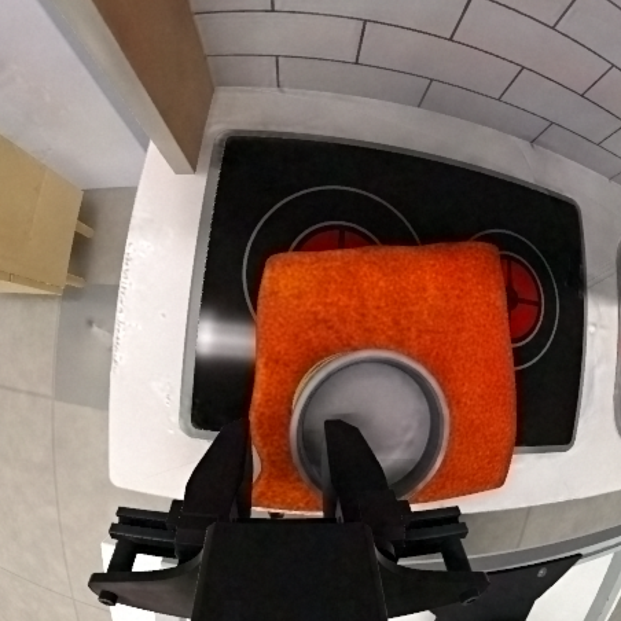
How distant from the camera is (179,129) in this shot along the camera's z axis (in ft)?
0.551

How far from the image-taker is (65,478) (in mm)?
645

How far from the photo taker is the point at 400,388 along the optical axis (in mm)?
142

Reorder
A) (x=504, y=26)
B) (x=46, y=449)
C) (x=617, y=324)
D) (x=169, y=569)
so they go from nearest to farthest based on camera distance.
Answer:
(x=169, y=569) < (x=504, y=26) < (x=617, y=324) < (x=46, y=449)

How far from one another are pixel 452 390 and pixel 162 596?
0.569 ft

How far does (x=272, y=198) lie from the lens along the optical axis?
202mm

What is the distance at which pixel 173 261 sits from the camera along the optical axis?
0.660ft

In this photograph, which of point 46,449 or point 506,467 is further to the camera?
point 46,449

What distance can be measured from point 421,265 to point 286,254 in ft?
0.246

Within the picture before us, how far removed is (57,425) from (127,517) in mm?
823

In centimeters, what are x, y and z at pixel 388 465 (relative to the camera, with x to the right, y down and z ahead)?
(3.4, 6.4, 13.8)

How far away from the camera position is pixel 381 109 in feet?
0.729

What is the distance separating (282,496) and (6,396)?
2.956 feet

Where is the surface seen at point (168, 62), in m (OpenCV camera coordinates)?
(-0.065, -0.123, 0.135)

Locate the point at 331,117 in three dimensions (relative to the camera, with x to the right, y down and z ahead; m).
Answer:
(0.016, -0.131, 0.219)

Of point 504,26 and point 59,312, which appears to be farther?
point 59,312

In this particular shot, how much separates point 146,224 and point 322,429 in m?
0.161

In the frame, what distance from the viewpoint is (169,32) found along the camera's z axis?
12.7 centimetres

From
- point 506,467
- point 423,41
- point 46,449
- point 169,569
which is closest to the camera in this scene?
point 169,569

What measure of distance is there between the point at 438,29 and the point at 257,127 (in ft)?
0.428

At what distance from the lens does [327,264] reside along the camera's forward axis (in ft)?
0.624

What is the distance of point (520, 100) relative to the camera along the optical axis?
7.46 inches

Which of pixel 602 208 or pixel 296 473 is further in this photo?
pixel 602 208
